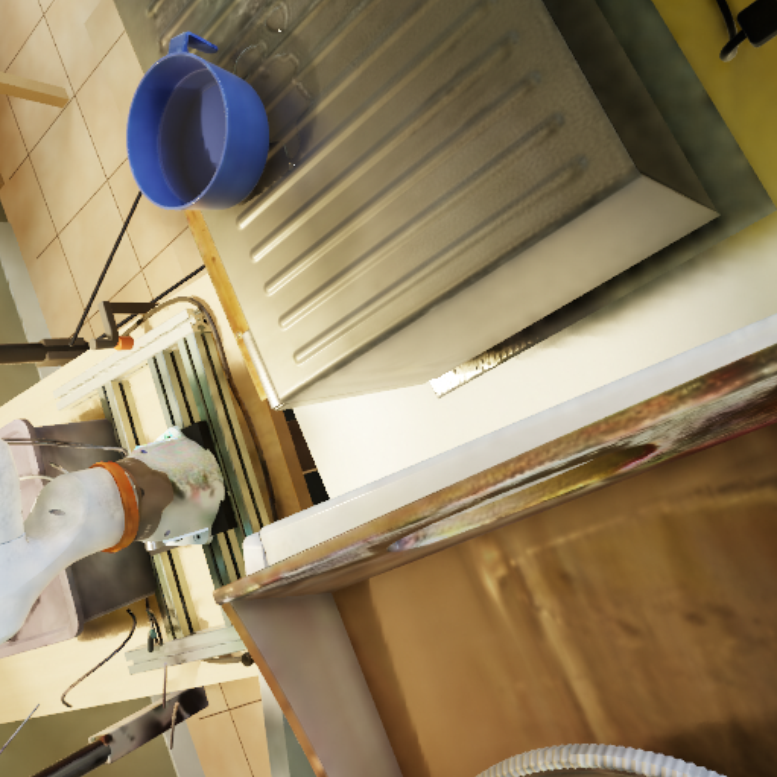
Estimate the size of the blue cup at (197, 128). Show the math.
Actual size ≈ 12.9 cm
Edge pixels: (197, 35), (197, 209)
Size in pixels = 209 - 35 = 174 px
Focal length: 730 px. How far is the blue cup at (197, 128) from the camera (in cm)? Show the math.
Depth = focal length * actual size / size in pixels = 730 * 12.9 / 174 = 54.1 cm
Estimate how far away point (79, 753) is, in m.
1.116
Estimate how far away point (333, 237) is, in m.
0.501
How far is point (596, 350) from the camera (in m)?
0.663
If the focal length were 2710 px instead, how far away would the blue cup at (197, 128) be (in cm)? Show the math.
Depth = focal length * actual size / size in pixels = 2710 * 12.9 / 174 = 200.9 cm
